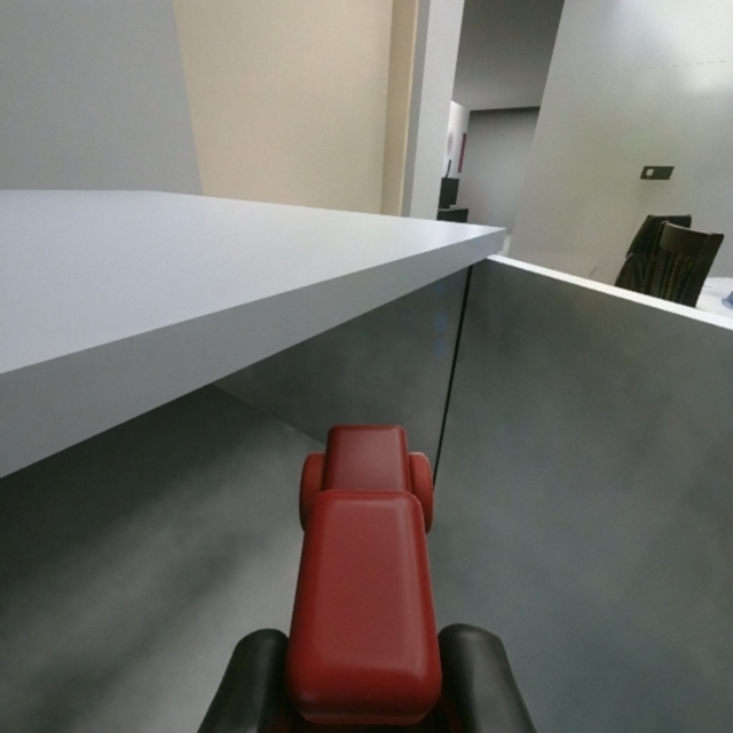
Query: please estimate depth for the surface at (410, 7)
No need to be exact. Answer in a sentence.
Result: The surface at (410, 7) sits about 41 inches away.
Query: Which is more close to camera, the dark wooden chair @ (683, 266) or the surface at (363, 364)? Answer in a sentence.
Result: The surface at (363, 364) sits closer.
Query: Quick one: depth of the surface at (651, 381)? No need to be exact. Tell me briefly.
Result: About 7 inches.
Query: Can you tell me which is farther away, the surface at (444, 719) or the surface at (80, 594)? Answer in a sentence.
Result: The surface at (80, 594) is deeper.
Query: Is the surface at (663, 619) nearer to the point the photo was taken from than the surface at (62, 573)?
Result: Yes.
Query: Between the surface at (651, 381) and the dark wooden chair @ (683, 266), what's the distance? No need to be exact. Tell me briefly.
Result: 55 inches or so.
